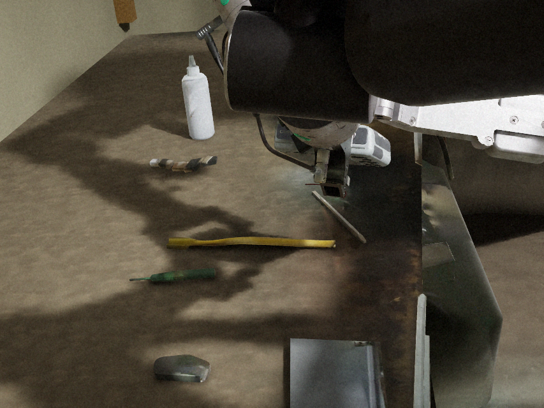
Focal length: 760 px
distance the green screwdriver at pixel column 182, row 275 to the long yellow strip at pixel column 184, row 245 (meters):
0.067
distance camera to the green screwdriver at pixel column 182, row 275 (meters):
0.809
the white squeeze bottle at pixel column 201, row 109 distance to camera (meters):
1.148
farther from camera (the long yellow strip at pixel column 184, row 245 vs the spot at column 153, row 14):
spot at column 153, row 14
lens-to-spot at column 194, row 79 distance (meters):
1.129
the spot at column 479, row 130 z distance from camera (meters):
0.493
